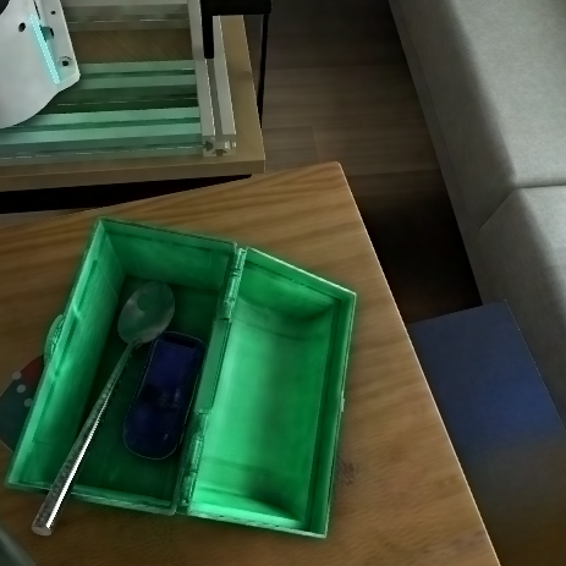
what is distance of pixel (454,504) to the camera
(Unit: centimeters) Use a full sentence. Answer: In this image, the depth of pixel (454,504) is roughly 31.0 centimetres.
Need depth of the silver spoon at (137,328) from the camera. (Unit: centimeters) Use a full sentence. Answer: Judging by eye, the silver spoon at (137,328) is 33.0 centimetres from the camera.
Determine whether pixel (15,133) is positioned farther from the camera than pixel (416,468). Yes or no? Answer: Yes
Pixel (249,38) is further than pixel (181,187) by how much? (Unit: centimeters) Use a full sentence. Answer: Taking pixel (181,187) as the reference, pixel (249,38) is farther away by 105.0 centimetres.
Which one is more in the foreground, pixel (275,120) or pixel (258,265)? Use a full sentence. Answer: In the depth comparison of pixel (275,120) and pixel (258,265), the closer one is pixel (258,265).
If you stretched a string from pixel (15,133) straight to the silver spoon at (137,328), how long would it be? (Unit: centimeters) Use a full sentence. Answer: The actual distance between pixel (15,133) and the silver spoon at (137,328) is close to 38.0 centimetres.
